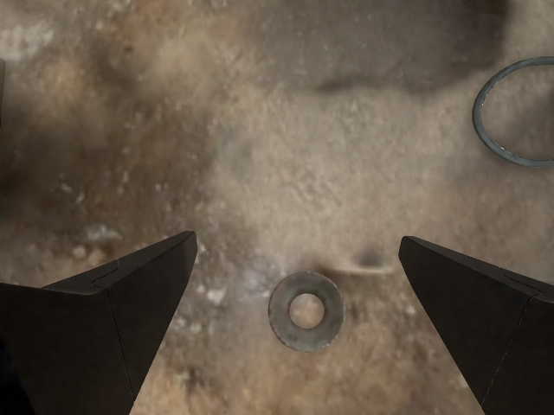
Prompt: Quick one: point (472, 323) or the small grey disc at (331, 309), which is farther out from the camera? Answer in JSON.
Response: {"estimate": "small grey disc at (331, 309)"}

Prompt: What's the z-distance of the grinder power cord at (486, 137) from the camera in m? Roughly is fine. Answer in JSON.
Response: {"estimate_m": 0.20}

Prompt: Depth of point (110, 379) from the viewer in m? Roughly is fine. Answer in JSON.
Response: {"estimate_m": 0.06}

Prompt: Figure out the depth difference between point (419, 263) and the closer point (112, 381)
Measure in m. Roughly is fine. Answer in JSON.
Response: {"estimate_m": 0.03}

Prompt: I want to know how far point (140, 331) is from the camera. Measure in m. Roughly is fine. Answer in JSON.
Response: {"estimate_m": 0.07}

Prompt: Depth of point (431, 256) from the viewer in m? Roughly is fine. Answer in JSON.
Response: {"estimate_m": 0.09}

